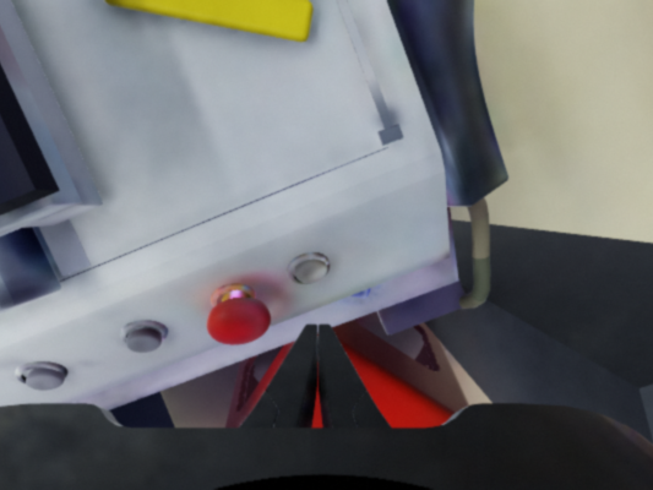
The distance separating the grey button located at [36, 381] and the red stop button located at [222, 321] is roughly 98 mm.
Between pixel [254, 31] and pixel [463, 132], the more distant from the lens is pixel [463, 132].
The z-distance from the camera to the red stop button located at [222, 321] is 152 mm.
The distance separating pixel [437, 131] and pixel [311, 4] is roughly 91 mm.
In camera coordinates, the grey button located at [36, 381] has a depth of 169 mm.
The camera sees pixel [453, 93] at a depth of 180 mm.
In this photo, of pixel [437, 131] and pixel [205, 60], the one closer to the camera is pixel [205, 60].
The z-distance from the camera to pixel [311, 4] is 133 mm.
